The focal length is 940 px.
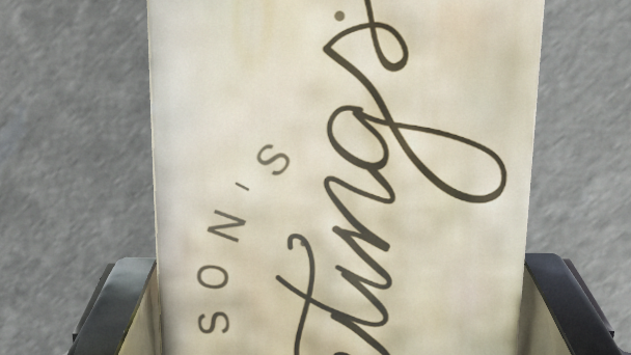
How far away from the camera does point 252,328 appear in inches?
5.23

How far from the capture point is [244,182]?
126 millimetres

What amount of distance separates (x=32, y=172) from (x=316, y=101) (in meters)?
0.15

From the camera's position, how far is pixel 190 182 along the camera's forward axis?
12.6cm

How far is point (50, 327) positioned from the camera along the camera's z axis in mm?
265

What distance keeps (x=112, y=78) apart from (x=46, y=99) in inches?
0.73

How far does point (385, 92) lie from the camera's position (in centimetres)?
12.2

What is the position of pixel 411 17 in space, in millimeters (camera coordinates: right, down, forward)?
(12, -20, 119)

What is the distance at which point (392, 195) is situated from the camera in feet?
0.41

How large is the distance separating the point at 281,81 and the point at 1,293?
0.17 m

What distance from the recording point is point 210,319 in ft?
0.43

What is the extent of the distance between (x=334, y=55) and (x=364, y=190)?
0.02m

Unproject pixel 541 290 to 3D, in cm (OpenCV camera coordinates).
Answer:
(3.0, 1.5, 12.8)

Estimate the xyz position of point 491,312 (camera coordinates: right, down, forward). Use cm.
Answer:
(2.4, 1.9, 13.2)

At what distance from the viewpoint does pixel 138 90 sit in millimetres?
245

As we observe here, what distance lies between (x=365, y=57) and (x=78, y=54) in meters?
0.14

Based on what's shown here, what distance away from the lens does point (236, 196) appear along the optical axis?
0.416ft
